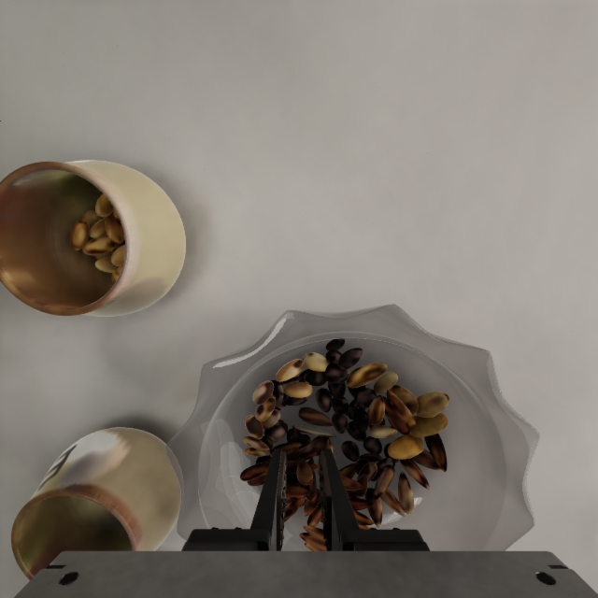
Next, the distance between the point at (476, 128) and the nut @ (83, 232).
Approx. 220 millimeters.
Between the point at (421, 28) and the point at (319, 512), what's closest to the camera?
The point at (421, 28).
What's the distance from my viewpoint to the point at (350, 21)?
Approx. 183 millimeters.
